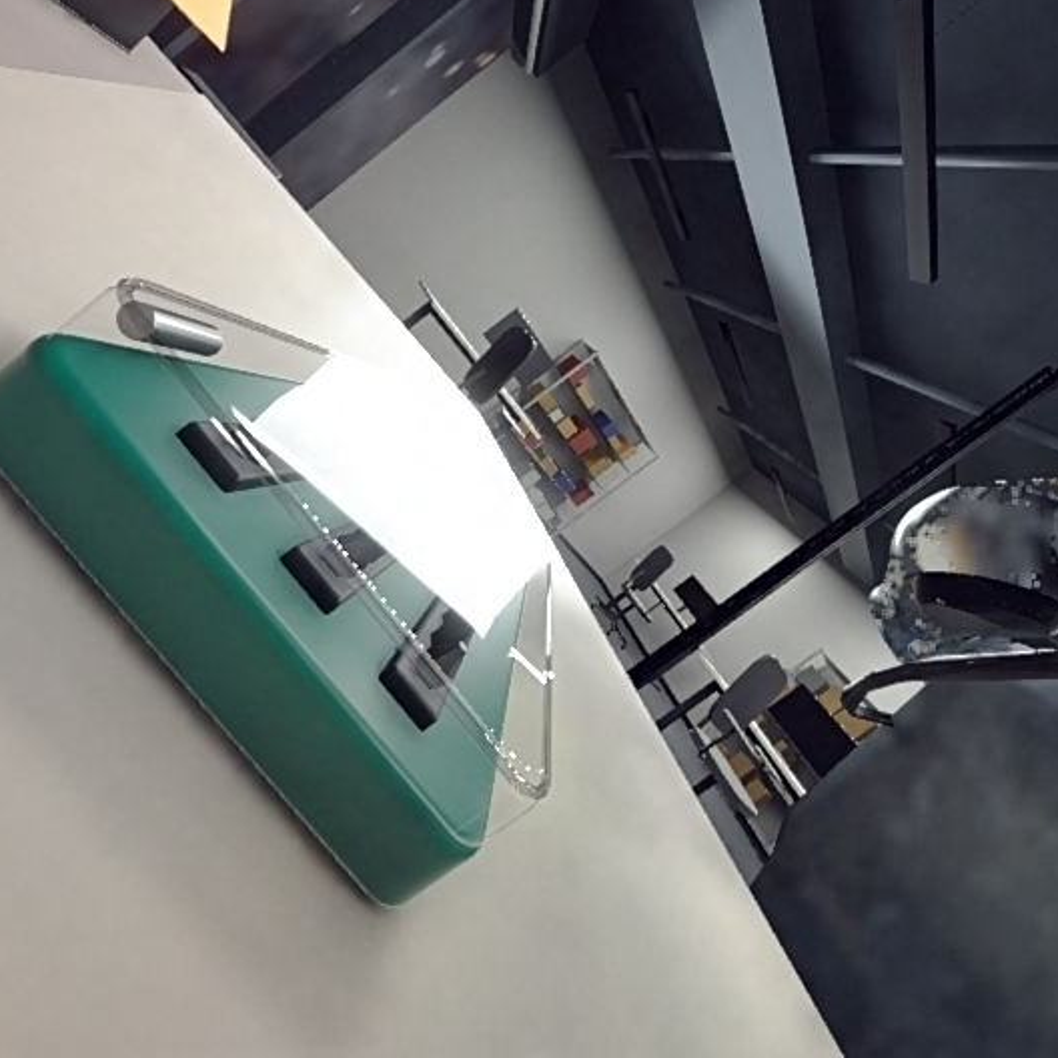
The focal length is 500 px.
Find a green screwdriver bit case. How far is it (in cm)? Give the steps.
Location: (159, 483)
Edge pixels: (95, 298), (534, 804)
Size in the image = √((534 − 95)² + (804 − 298)²) = 670 px
True size ≈ 9.0 cm
Depth = focal length × true size / size in the image = 500 × 9.0 / 670 = 6.7 cm
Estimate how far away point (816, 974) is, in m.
0.322
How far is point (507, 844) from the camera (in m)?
0.111
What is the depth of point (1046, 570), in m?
0.236
